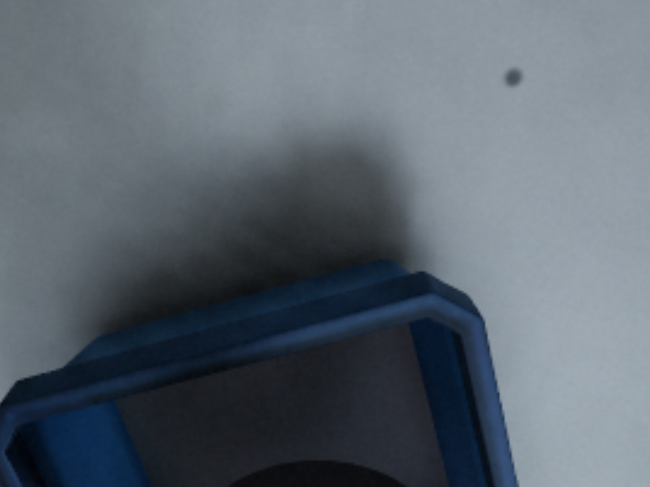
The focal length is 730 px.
[request] I want to know how far point (105, 141) is from the camera. Give it in inches.
[reply] 7.4
[request] Can you tell how far point (646, 132) is from the camera? Give it in inches.
[reply] 7.7
[request] How far does the camera sit from point (551, 267)? Give it in inches.
[reply] 8.1
[request] Work out how far point (449, 197) is from the camera's viewpoint. Give it in inches.
[reply] 7.8
[request] Distance of point (619, 158) from the lens? Give it in inches.
[reply] 7.8
[request] is the camera less than 20 in away from point (124, 226)
[reply] Yes
[request] Could you estimate how far point (542, 110) is from the camera? Give it in inches.
[reply] 7.6
